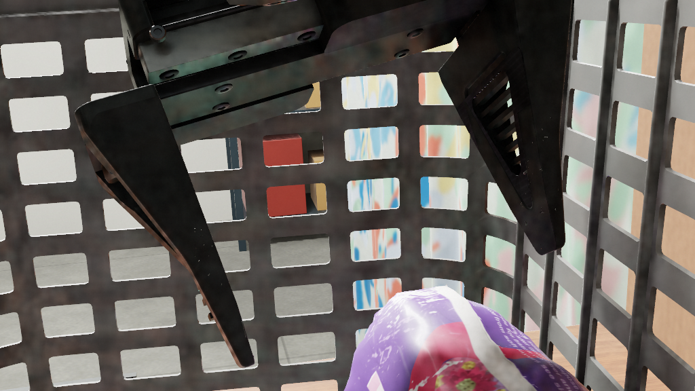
What depth does the camera see the point at x=469, y=124 at (m)? No need to be exact. Tell me briefly.
Approximately 0.29 metres.
What depth does the camera see the point at x=416, y=165 at (m)? No need to be exact. Tell me briefly.
Approximately 0.38 metres.
What depth does the camera see the point at x=549, y=123 at (m)? No need to be exact. Tell me briefly.
Approximately 0.24 metres.
